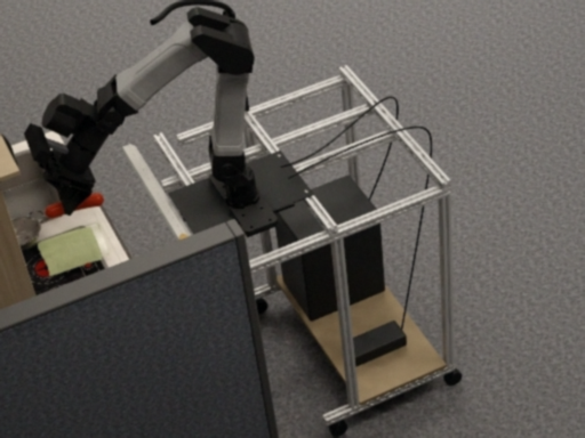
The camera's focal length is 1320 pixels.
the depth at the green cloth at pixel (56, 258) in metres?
2.59
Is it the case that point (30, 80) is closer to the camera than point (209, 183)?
nope
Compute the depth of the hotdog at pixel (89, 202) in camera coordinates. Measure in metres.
2.57
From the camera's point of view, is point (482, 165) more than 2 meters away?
yep
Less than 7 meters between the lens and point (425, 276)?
yep
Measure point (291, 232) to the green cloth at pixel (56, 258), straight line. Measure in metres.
0.63
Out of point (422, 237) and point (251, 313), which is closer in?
point (251, 313)
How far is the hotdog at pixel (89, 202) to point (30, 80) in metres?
1.69
